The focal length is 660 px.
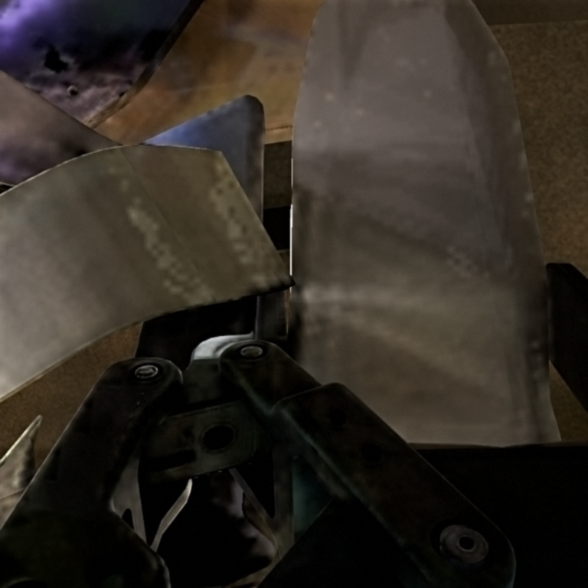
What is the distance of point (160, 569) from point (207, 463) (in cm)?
4.4

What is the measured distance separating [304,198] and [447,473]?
75mm

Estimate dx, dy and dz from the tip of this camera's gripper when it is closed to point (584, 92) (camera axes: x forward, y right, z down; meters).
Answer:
(0.904, 0.446, -0.331)

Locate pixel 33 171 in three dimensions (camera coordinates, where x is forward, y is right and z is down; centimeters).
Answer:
(16.7, -6.6, -3.1)

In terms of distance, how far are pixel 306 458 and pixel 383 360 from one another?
58mm

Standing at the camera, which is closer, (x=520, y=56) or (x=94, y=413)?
(x=94, y=413)

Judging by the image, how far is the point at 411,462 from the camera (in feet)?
0.28

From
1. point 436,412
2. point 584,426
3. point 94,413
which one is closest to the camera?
point 94,413

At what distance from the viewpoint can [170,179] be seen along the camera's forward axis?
12.9 centimetres

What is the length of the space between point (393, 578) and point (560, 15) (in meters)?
1.21

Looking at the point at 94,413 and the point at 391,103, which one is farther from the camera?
the point at 391,103

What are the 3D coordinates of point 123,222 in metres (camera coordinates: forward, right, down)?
(0.117, -0.030, -0.013)

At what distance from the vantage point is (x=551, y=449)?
0.10 meters

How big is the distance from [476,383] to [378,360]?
0.074ft

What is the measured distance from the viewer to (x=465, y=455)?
97 mm

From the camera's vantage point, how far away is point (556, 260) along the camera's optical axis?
1.05 meters

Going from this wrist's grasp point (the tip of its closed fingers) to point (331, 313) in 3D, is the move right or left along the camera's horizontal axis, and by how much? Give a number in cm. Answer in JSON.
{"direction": "left", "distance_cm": 2.1}

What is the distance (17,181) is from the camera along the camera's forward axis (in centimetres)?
16.6

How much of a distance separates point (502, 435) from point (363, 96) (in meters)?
0.08

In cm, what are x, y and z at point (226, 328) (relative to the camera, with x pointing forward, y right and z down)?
(15.4, -1.6, 0.8)

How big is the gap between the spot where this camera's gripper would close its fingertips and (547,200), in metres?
0.98

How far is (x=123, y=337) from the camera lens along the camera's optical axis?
1072 mm

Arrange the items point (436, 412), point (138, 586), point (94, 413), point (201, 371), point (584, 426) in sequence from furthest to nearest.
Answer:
point (584, 426) → point (436, 412) → point (201, 371) → point (94, 413) → point (138, 586)

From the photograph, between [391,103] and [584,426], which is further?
[584,426]

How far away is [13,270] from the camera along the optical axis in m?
0.11

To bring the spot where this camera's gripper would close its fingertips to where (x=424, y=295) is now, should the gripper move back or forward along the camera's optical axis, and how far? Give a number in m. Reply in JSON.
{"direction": "back", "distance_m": 0.024}

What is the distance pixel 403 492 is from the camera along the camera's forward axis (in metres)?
0.08
